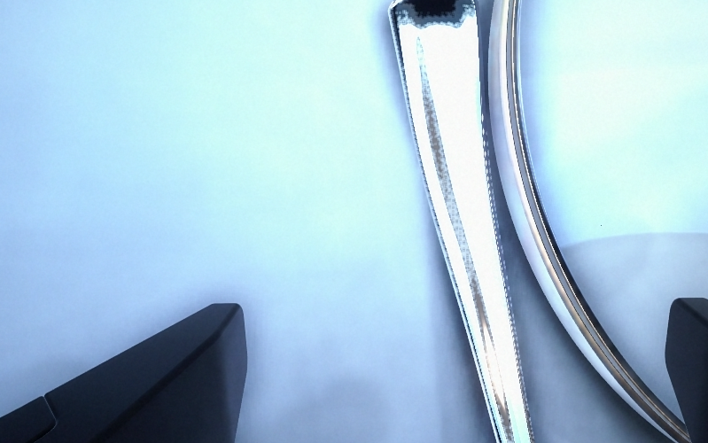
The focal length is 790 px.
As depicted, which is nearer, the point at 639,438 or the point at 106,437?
the point at 106,437

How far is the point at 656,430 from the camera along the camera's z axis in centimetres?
14.7

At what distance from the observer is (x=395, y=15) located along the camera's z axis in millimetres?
141

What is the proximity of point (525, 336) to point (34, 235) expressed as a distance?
87 millimetres

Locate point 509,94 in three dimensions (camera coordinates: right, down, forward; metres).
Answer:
(0.026, -0.022, 0.134)

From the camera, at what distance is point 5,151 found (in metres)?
0.131

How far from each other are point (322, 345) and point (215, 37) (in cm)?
5.7

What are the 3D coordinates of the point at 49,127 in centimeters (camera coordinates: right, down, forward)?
(-5.0, -1.6, 13.3)

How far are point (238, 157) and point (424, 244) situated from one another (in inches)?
1.43

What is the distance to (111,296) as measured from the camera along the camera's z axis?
132mm

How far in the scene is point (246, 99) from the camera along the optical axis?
0.456 feet

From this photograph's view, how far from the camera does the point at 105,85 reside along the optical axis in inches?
5.31

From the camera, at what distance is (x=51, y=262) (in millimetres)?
131

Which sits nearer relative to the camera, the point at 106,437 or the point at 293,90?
the point at 106,437

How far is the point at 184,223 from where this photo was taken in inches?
5.33

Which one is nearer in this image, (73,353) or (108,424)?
(108,424)

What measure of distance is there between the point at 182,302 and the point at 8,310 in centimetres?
2.7
